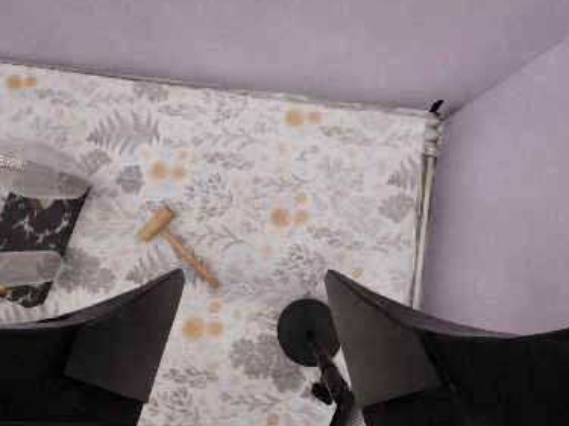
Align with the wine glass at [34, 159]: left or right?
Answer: left
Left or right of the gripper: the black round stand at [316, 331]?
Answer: right
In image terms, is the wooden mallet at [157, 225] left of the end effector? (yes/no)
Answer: Yes.
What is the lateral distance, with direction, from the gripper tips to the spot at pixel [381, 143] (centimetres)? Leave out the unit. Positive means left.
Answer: -24.1
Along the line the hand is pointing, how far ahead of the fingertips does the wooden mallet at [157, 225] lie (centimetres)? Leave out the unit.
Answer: 21.7
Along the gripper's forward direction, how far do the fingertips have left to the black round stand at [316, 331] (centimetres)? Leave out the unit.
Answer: 7.2
